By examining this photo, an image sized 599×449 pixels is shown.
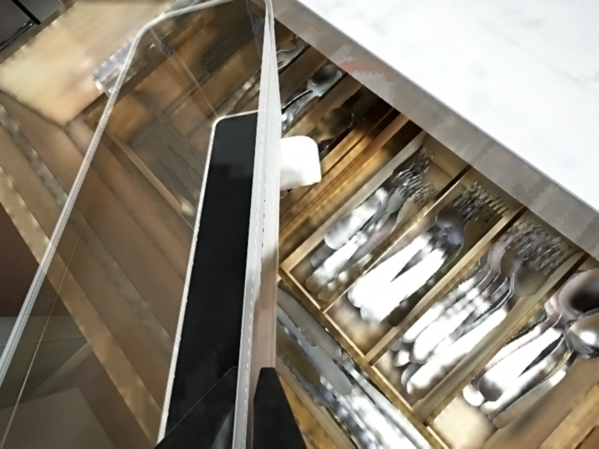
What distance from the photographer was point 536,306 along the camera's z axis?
0.949ft

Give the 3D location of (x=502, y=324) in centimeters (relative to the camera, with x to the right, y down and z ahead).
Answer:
(20.2, 10.0, 31.0)

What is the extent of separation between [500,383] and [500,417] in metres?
0.032

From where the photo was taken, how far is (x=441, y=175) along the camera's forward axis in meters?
0.383

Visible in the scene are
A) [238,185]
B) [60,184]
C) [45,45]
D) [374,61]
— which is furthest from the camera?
[45,45]

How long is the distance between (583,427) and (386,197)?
0.855ft

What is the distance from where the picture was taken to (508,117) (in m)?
0.182

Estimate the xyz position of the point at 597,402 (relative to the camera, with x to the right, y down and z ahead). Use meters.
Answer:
(0.245, 0.146, 0.256)

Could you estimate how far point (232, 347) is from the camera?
138 millimetres

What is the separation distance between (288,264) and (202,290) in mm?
200

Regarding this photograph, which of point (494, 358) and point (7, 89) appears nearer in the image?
point (494, 358)

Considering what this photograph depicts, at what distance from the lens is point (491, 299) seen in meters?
0.315

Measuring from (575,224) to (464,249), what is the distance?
151 millimetres

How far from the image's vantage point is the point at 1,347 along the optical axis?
31.65 inches

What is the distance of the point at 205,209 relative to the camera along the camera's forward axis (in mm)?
179

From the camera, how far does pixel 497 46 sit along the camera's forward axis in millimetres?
195

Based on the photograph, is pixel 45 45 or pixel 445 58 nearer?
pixel 445 58
